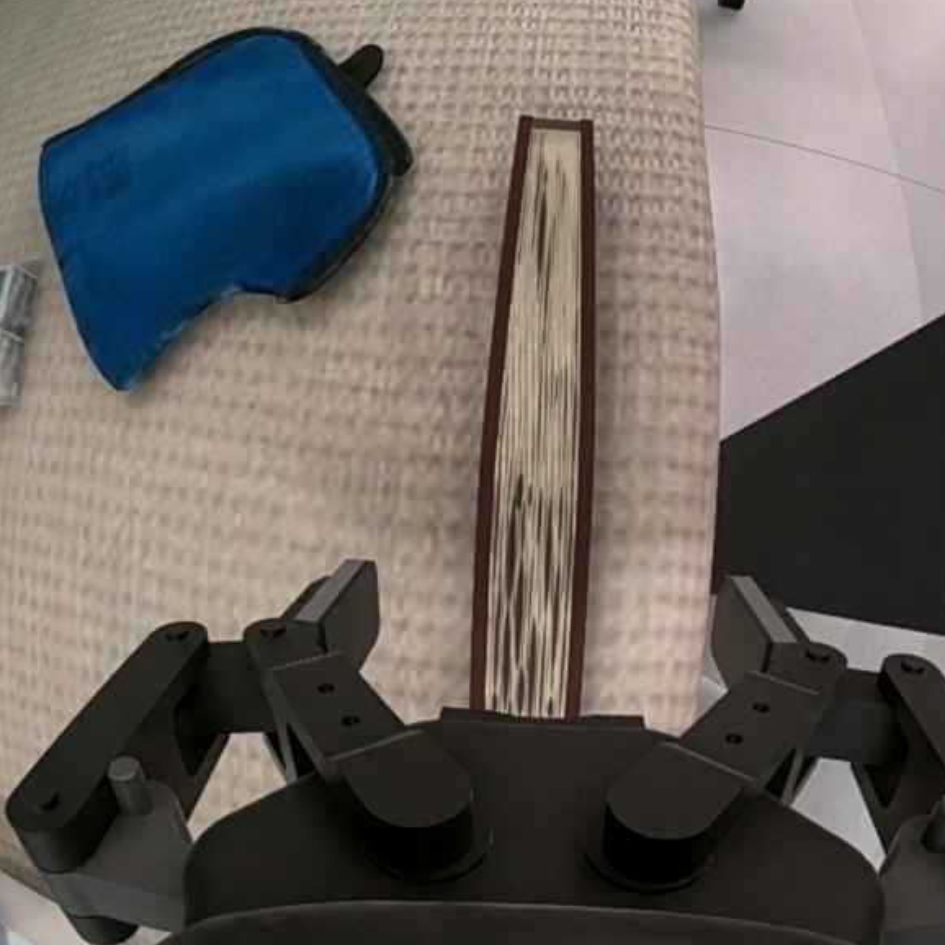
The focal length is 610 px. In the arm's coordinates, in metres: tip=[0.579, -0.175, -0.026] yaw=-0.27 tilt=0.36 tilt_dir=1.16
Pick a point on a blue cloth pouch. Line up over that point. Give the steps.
Blue cloth pouch: pixel (283, 126)
Going straight down, the gripper lands at: (543, 590)
Error right in the image ≈ -0.105 m
Error up in the image ≈ 0.161 m
Image right, in the arm's axes = (cos(yaw), sin(yaw)) = (cos(-0.27), sin(-0.27)) = (0.964, -0.267)
Image up, in the arm's axes = (-sin(yaw), cos(yaw)) = (0.267, 0.964)
Move = error right × image right + error up × image up = -0.105 × (0.964, -0.267) + 0.161 × (0.267, 0.964) = (-0.058, 0.183) m
New position = tip + move = (0.579, -0.175) + (-0.058, 0.183) = (0.521, 0.008) m
Length of the move = √((-0.058)² + 0.183²) = 0.192 m
Lined up before the move (within 0.02 m)? 0.192 ≥ 0.02, so no
